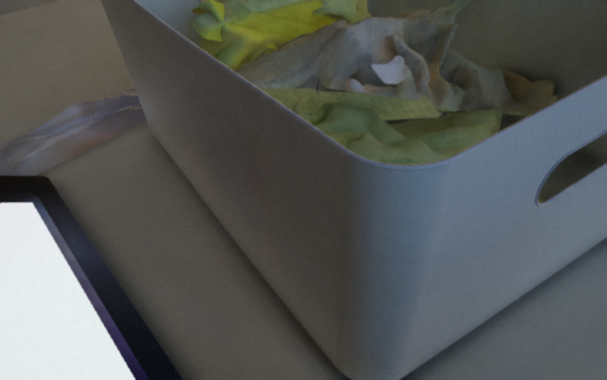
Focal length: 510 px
Query: Can you tell me whether the spot at x=132, y=356 or the spot at x=71, y=93 is closer to the camera?
Result: The spot at x=132, y=356 is closer to the camera.
Query: Could you estimate how far the spot at x=432, y=170 is from the camera?
Result: 168 millimeters from the camera.
Query: What's the depth to the spot at x=422, y=174?
Result: Roughly 168 millimeters.
Query: What's the depth of the spot at x=554, y=132 in this frame?
Result: That's 203 millimeters.
